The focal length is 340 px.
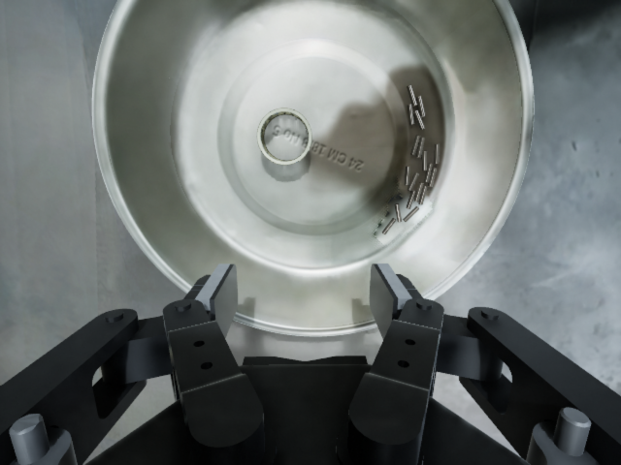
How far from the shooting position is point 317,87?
0.217m

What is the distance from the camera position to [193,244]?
223 mm

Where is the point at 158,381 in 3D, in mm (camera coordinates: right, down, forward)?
(-121, 119, 274)

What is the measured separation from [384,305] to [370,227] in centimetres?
11.9

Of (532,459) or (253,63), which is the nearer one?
(532,459)

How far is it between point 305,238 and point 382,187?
0.065m

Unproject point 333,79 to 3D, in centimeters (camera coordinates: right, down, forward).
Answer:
(1.4, -9.6, 21.6)

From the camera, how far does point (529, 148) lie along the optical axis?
18.7cm

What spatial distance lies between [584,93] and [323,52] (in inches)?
6.85

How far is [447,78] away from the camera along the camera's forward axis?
216mm

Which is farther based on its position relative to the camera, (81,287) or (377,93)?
(81,287)

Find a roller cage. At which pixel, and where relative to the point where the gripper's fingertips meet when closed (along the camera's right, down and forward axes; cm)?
(303, 154), offset (-0.2, -7.1, 5.6)

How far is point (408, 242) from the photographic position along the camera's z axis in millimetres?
241

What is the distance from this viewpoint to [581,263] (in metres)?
0.254

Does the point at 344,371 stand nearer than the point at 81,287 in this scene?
Yes

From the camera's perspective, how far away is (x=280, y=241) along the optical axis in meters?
0.245

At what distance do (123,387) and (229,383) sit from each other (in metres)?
0.057

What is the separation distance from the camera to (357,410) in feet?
0.192
